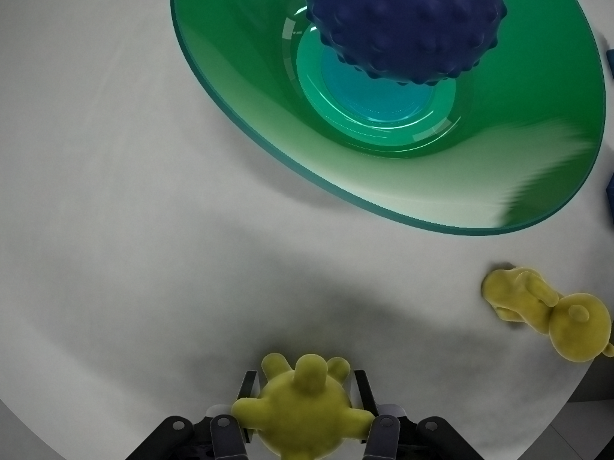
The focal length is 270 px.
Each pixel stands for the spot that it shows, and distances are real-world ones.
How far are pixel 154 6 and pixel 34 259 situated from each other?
211 mm

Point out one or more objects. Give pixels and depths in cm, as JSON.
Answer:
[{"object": "yellow knobbed toy", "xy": [308, 412], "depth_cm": 9.6}]

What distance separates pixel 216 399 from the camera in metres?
0.15

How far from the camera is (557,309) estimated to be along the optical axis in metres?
0.10

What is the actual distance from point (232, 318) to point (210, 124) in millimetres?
108

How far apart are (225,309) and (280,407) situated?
0.213 feet

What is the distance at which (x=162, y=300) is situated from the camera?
5.65 inches

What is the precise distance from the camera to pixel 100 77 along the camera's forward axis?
12.1 cm

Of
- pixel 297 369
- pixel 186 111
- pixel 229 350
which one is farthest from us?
pixel 229 350

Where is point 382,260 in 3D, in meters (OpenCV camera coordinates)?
(0.041, 0.017, 0.141)

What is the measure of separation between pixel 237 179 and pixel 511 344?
0.739 ft

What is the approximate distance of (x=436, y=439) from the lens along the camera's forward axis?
72mm

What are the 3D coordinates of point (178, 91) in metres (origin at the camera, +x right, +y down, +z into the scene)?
(-0.071, -0.077, 0.125)

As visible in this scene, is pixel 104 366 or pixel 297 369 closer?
pixel 297 369

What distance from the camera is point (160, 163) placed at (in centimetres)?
13.1

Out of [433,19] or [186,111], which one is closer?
[433,19]

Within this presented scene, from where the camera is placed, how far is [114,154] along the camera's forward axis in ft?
0.42

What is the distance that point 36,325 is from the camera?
148 mm
